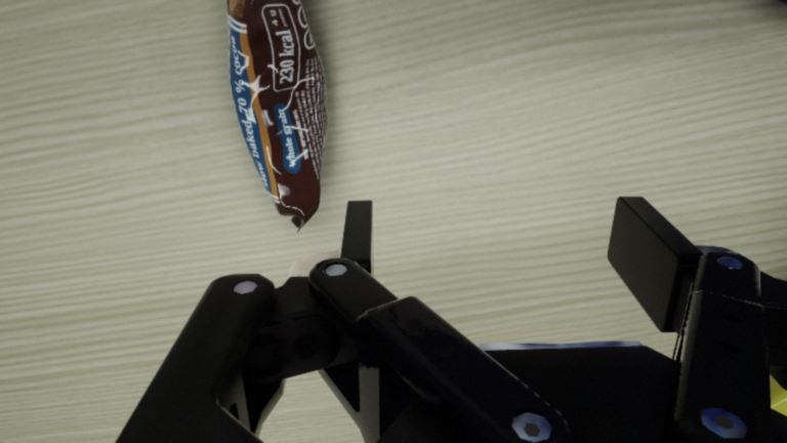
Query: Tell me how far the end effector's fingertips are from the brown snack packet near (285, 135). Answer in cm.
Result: ~11 cm
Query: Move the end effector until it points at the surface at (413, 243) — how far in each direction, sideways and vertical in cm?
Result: left by 2 cm and down by 6 cm
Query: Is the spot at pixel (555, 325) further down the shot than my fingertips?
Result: yes
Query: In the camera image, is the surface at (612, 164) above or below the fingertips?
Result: above
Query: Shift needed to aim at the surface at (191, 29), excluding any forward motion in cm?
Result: left by 12 cm and up by 4 cm
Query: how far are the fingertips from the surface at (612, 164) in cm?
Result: ~13 cm
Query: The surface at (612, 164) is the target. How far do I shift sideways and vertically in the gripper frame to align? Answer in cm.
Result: right by 8 cm and down by 2 cm
